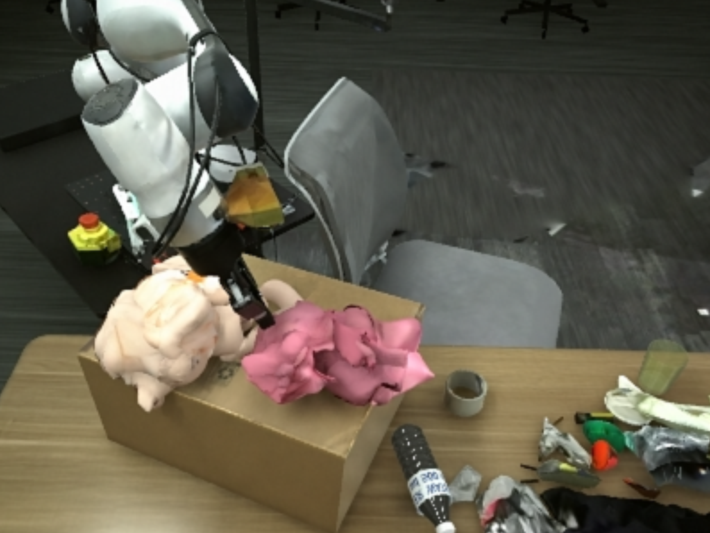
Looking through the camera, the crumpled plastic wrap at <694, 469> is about 112.7 cm away.
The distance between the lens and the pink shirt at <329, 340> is 89.1 cm.
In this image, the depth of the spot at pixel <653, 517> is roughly 106.9 cm.
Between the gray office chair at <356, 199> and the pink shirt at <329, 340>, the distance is 68.4 cm.
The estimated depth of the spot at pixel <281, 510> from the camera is 109.4 cm.
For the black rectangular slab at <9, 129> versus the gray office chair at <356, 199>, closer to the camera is the gray office chair.
